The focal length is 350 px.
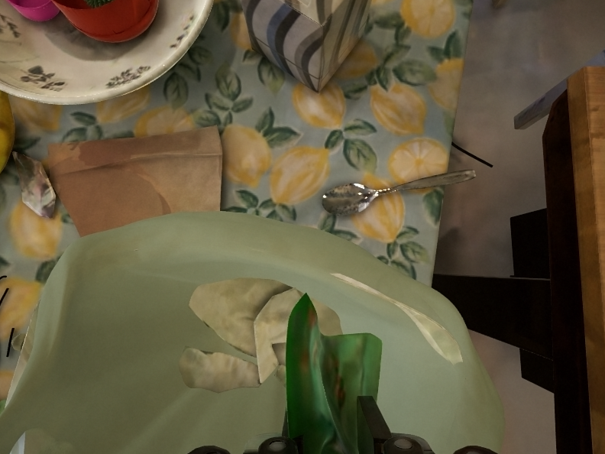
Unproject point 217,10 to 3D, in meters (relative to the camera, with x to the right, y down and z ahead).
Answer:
(-0.117, -0.299, 0.482)

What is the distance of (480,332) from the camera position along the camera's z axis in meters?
0.670

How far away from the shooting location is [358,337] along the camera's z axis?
6.84 inches

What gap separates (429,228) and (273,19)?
30.6 centimetres

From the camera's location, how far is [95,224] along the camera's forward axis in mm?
440

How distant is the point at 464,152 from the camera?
1.225m

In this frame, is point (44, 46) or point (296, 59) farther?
point (44, 46)

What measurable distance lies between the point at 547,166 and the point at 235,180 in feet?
1.407

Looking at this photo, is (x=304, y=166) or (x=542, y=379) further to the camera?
(x=542, y=379)

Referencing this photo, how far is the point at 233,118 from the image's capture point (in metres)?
0.462

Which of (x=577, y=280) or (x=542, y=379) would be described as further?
(x=542, y=379)

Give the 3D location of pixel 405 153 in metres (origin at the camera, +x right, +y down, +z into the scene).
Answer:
(0.135, -0.097, 0.457)

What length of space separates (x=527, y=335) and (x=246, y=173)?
483 mm

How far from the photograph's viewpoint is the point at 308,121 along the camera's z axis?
461 millimetres

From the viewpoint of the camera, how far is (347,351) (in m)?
0.166

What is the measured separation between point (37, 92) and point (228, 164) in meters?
0.227

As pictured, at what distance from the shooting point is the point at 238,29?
0.478 meters
